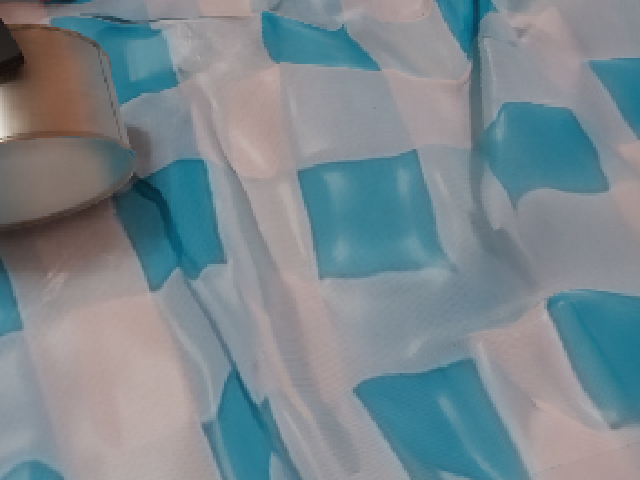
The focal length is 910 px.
(1) From the viewpoint of this shot, is the spot at pixel (536, 232) under 0.22 meters away? Answer yes or no.
Solution: No
(2) How far is the metal tin at (41, 132) from me, looking through this camera? A rough figure will do.
Solution: 0.34 meters
(3) Need the closer of the spot at pixel (507, 414) and the spot at pixel (592, 65) to the camera.
Solution: The spot at pixel (507, 414)
(4) Checking: how far is the spot at pixel (418, 212) from my camera right now? A rough figure will do.
Solution: 0.43 meters
(5) The spot at pixel (307, 336) is how far from the camera? A rough figure will do.
Solution: 0.41 meters
(6) Distance of the spot at pixel (607, 281) from the lens? A rough figure will do.
Solution: 0.43 meters
(7) Looking at this photo, what's the depth of the spot at pixel (603, 305)? A rough figure will do.
Solution: 0.41 meters
(8) Let me check the distance from the metal tin at (41, 132) to the spot at pixel (607, 281). A rough figure will do.
Solution: 0.27 meters
